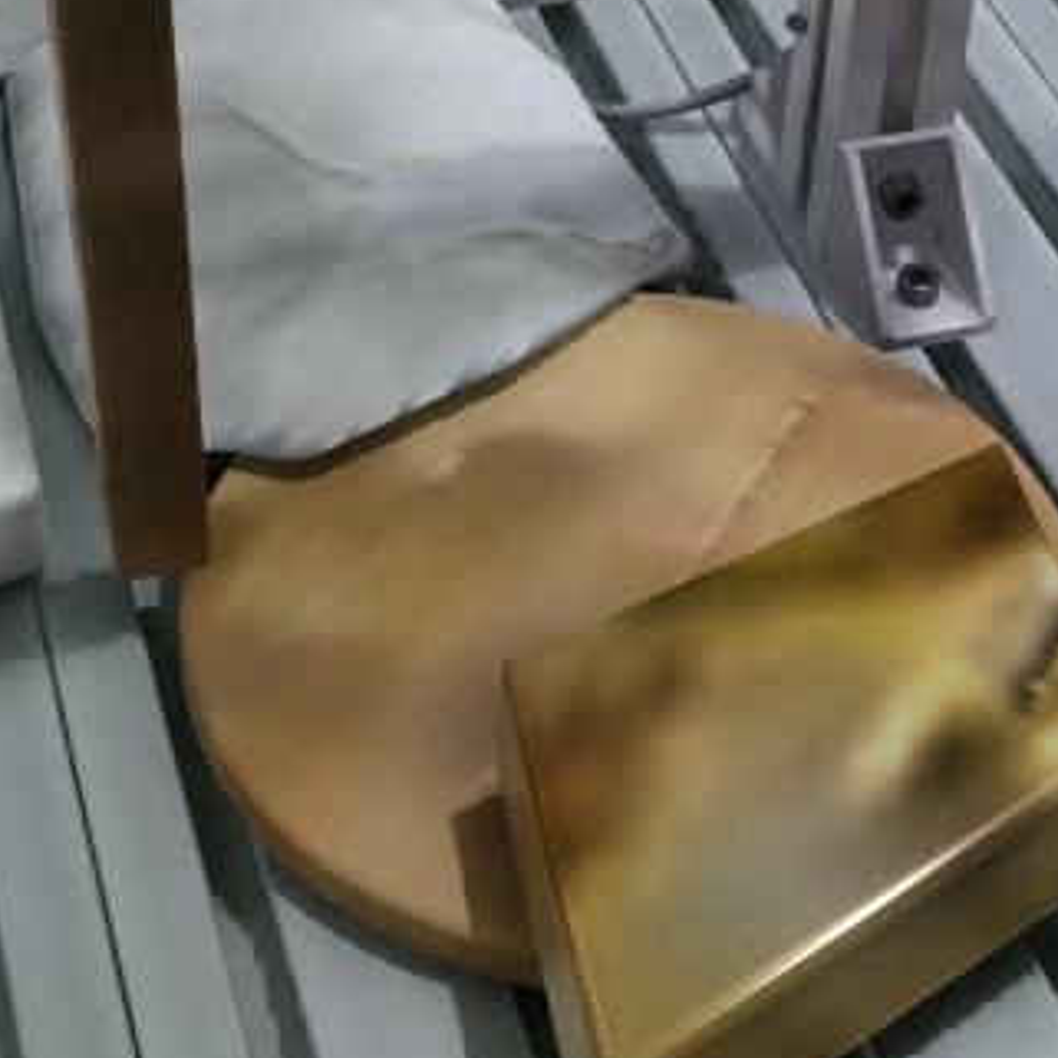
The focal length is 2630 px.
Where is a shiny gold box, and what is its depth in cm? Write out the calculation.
Location: (786, 700)
Opposite edges: (702, 573), (899, 1014)
Span in the image = √((899 - 702)² + (1014 - 573)²) = 483 px
Real span ≈ 8.2 cm
Distance = focal length × real span / span in the image = 2630 × 8.2 / 483 = 44.7 cm
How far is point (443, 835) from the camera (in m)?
0.458
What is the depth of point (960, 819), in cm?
42.5
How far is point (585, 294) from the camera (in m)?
0.566
